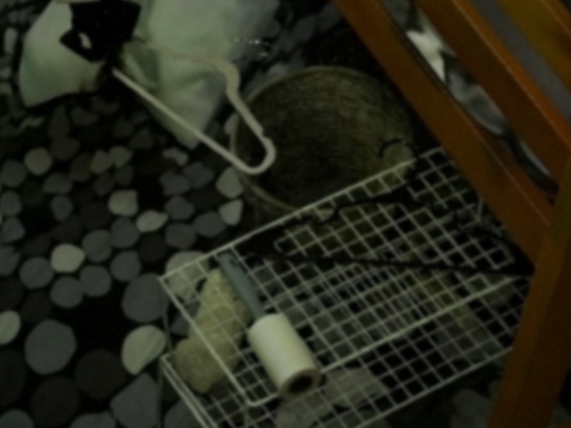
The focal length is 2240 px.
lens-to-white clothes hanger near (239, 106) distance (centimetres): 318
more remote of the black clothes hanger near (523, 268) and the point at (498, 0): black clothes hanger near (523, 268)
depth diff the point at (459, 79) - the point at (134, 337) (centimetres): -66
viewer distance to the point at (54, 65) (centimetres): 366
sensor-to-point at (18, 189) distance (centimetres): 354
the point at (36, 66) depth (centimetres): 367
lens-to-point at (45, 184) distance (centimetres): 355
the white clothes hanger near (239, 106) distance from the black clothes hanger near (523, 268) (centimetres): 46
